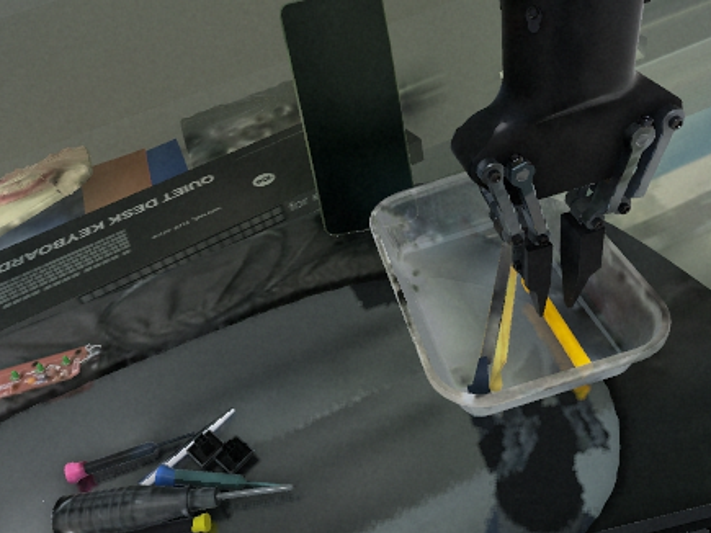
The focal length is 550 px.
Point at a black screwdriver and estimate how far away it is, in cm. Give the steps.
Position in the image: (123, 509)
Opposite edges: (50, 520), (292, 484)
Size in the image = √((292 - 50)² + (520 - 484)²) = 245 px
Physical size ≈ 12.2 cm
Distance = focal length · physical size / size in the image = 550 · 12.2 / 245 = 27.4 cm
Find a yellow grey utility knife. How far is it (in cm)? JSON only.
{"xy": [504, 298], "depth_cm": 33.3}
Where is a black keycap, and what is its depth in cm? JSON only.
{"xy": [213, 445], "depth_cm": 30.6}
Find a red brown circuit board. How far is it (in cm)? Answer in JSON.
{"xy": [28, 380], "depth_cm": 36.7}
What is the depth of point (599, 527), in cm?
24.0
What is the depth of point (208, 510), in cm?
28.5
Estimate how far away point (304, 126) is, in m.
0.392
